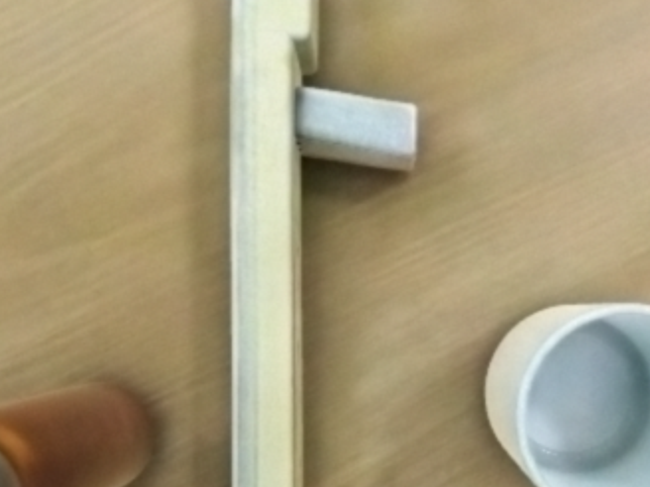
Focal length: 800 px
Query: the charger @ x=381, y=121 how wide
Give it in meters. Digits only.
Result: 0.049
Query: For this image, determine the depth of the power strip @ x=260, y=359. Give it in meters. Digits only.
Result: 0.306
